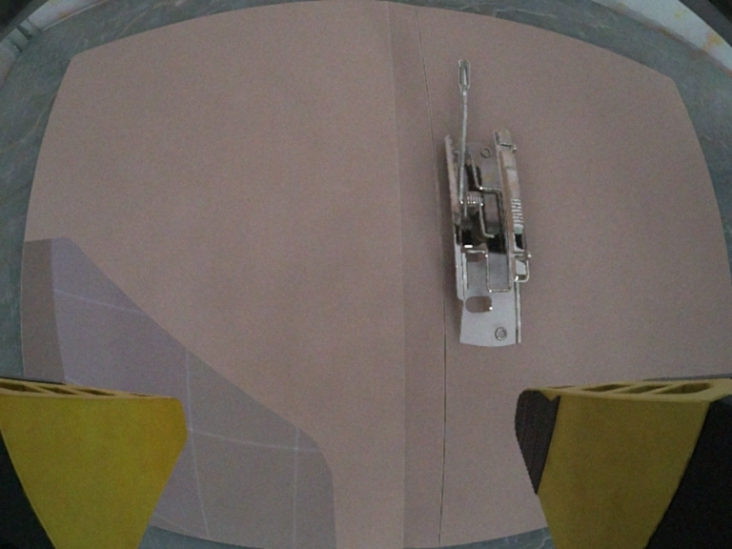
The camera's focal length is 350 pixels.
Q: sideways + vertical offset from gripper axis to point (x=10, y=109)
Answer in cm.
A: Left: 34.6 cm, up: 19.0 cm
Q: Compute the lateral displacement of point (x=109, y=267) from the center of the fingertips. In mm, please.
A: Left: 126 mm
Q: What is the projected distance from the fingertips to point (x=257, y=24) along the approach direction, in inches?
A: 3.8 in
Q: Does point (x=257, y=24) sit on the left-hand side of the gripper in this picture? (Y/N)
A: Y
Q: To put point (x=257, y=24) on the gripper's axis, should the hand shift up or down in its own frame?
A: Up
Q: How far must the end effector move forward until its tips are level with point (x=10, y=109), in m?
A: 0.119 m
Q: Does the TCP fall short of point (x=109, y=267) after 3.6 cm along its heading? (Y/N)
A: Y
